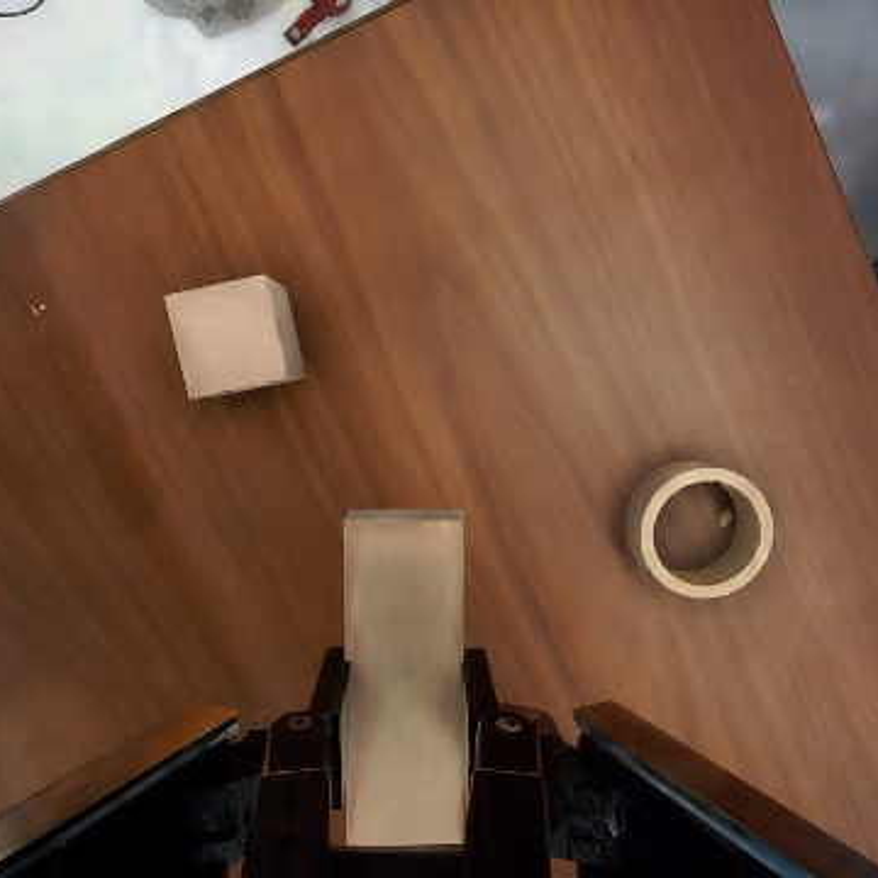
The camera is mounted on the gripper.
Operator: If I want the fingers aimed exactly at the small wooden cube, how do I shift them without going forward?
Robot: 1.9 inches left and 3.6 inches up
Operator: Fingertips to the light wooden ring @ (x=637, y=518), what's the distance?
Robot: 3.4 inches
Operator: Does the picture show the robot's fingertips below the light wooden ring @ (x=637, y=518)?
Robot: yes
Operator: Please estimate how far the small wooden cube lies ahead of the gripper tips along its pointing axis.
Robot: 0.6 inches
